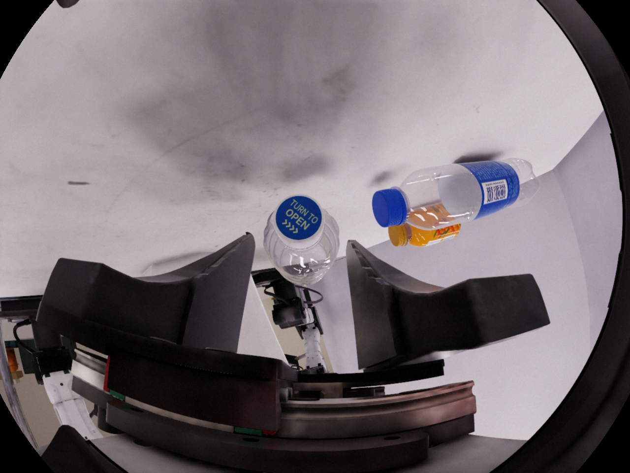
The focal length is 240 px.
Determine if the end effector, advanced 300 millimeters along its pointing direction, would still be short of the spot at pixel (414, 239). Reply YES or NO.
NO
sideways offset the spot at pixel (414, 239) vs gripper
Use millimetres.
Should be 163 millimeters to the right.
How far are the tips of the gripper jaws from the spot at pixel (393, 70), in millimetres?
Approximately 103 millimeters.
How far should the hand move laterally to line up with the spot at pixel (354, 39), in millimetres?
24 millimeters to the right or so.
